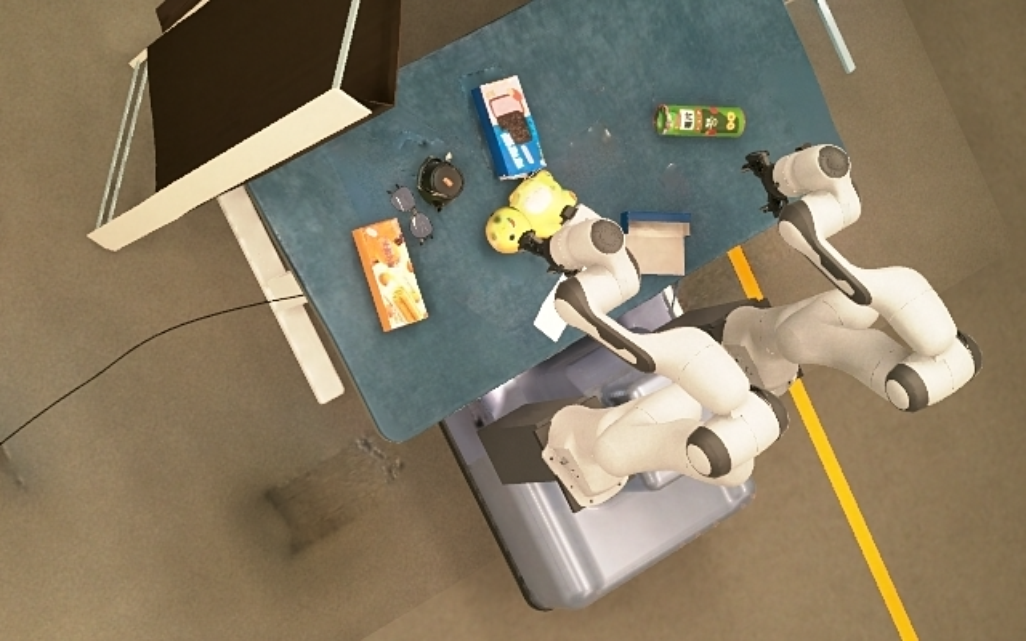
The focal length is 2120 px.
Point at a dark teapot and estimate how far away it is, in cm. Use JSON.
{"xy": [432, 197], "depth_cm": 455.3}
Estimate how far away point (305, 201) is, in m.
4.469
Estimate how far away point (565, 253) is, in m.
4.192
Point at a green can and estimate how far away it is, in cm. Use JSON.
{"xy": [704, 125], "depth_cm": 481.1}
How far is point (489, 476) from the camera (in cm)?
507.5
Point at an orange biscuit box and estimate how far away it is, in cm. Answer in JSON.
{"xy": [396, 266], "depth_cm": 448.4}
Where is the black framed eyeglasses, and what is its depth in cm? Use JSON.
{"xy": [401, 194], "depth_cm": 454.3}
